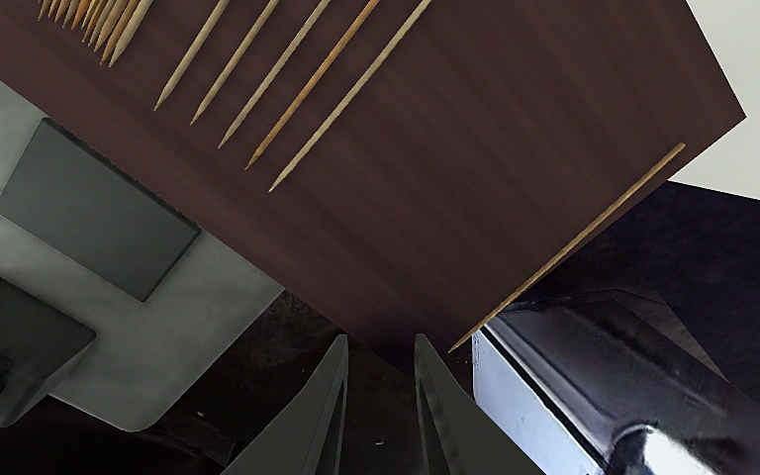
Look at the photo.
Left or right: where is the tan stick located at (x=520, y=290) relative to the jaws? right
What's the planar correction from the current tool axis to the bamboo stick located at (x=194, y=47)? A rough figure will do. 11 centimeters to the left, 10 centimeters up
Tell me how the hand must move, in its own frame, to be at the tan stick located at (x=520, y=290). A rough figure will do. 12 centimeters to the right, 7 centimeters down, 12 centimeters forward
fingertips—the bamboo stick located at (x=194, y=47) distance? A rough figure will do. 20 centimeters
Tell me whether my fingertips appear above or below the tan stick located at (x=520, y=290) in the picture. below
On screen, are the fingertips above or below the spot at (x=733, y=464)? above
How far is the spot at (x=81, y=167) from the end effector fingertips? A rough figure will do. 44 centimeters
